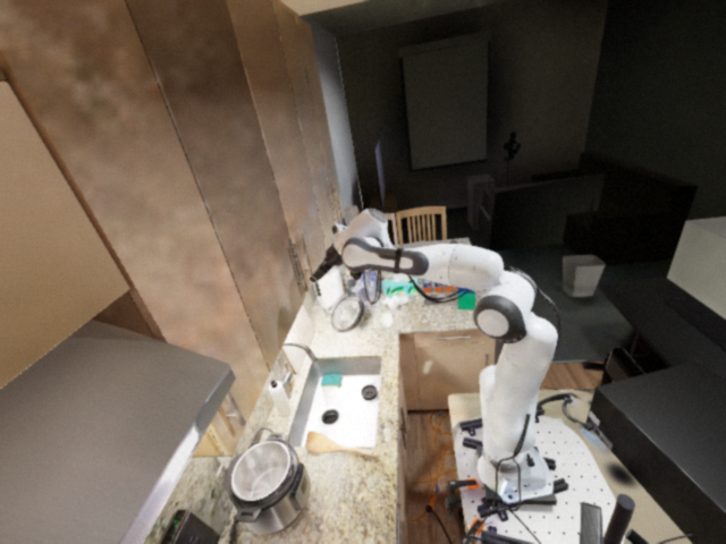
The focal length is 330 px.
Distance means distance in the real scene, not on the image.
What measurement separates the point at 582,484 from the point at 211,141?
58.24 inches

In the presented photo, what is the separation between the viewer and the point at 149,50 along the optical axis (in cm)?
58.5

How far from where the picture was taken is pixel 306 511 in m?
1.15

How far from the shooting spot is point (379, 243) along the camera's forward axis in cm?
94.7

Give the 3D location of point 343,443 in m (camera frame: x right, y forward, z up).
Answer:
(-0.093, 1.527, -0.804)

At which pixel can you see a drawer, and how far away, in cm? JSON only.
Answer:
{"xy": [419, 338], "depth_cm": 196.6}

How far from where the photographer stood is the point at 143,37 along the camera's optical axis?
575 mm

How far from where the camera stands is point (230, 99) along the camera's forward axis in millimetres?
845

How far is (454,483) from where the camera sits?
3.549 ft

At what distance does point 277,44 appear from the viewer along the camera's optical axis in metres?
1.18

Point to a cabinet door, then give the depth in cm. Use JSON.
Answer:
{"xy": [179, 37], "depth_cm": 66.8}

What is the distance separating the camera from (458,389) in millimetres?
2146

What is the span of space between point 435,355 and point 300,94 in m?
1.59

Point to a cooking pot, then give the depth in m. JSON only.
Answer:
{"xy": [269, 472], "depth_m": 1.218}

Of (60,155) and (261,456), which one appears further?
(261,456)

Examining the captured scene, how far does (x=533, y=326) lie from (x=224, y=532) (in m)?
1.24

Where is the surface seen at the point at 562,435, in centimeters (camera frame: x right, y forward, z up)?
(73.2, 120.0, -60.2)

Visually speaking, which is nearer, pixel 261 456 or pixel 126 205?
pixel 126 205

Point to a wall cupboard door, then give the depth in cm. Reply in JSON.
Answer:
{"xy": [268, 56], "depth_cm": 109.5}

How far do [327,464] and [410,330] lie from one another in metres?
0.85

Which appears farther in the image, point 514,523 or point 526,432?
point 514,523
